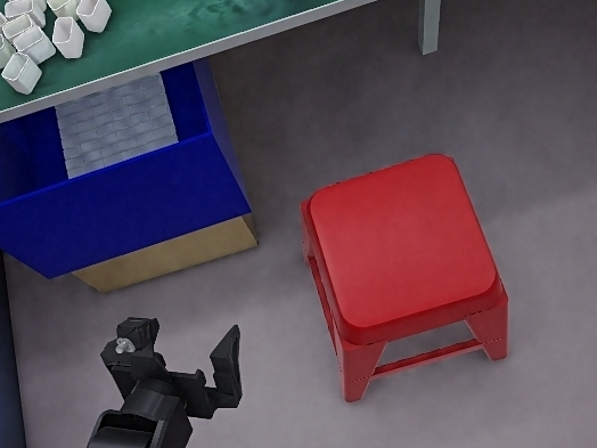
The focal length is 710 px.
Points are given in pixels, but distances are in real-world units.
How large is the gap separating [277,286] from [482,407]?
54.9cm

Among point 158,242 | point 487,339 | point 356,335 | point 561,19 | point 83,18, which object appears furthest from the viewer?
point 561,19

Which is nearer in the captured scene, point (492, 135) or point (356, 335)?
point (356, 335)

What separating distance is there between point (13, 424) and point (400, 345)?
93.1cm

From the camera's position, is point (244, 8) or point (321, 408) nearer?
point (244, 8)

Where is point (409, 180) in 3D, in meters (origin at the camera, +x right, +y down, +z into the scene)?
(0.200, -0.078, 1.291)

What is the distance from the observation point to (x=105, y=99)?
5.337 ft

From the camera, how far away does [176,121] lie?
163.4 cm

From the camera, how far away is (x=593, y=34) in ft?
6.088

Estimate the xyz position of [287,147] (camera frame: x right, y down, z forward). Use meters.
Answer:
(-0.029, -0.200, 1.867)

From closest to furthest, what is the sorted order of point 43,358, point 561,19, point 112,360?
1. point 112,360
2. point 43,358
3. point 561,19

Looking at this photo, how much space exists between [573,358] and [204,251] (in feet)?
2.885

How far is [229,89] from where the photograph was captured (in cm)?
195.4

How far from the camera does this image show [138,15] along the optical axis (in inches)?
43.43

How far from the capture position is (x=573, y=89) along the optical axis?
181.0cm

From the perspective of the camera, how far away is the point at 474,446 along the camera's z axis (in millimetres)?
1550

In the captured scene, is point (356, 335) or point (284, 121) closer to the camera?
point (356, 335)

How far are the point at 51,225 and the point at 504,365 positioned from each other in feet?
3.330

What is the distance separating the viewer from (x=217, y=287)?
1760mm

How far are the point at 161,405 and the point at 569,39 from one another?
1579mm

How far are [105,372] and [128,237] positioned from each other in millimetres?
437

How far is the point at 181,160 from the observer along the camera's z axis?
1.245 metres

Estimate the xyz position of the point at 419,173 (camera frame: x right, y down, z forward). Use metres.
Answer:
(0.219, -0.090, 1.293)
